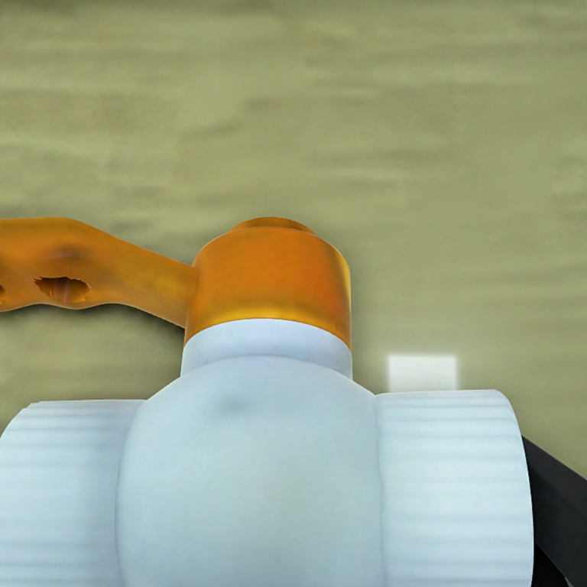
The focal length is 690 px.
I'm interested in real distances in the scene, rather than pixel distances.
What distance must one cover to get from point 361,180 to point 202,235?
0.113 ft

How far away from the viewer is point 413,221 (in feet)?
0.453

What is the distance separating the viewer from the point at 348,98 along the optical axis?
0.149 meters

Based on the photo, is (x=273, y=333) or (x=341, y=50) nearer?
(x=273, y=333)

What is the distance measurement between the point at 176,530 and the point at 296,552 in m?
0.014

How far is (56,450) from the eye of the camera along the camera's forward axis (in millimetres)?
92

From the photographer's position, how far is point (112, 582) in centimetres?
8.9

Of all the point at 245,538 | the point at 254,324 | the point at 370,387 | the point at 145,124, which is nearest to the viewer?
the point at 245,538

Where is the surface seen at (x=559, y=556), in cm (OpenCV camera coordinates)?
(3.3, 3.2, 8.5)

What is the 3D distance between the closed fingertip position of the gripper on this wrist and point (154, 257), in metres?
0.039

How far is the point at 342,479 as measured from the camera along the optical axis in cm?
8.3

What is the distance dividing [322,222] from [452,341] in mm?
35

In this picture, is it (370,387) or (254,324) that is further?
(370,387)

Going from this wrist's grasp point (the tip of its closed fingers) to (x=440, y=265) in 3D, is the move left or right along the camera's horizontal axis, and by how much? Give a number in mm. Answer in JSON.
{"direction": "right", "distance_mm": 34}

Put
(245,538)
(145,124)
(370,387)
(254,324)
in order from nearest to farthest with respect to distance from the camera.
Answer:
(245,538) → (254,324) → (370,387) → (145,124)

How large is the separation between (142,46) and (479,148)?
0.258 ft

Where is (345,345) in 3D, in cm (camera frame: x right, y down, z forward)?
(0.8, 0.8, 10.6)

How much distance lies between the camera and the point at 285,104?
149mm

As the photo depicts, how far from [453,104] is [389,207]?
28mm

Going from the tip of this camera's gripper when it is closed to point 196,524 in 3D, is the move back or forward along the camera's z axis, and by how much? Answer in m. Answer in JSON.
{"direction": "back", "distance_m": 0.032}

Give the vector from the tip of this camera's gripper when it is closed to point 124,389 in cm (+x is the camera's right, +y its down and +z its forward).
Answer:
(-2.7, -1.0, 1.7)

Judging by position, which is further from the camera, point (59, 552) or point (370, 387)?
point (370, 387)

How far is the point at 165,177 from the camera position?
14.5 centimetres

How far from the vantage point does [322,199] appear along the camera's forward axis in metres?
0.141

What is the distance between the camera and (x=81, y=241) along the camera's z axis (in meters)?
0.118

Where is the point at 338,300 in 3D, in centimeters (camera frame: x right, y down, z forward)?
(0.7, 0.1, 10.9)
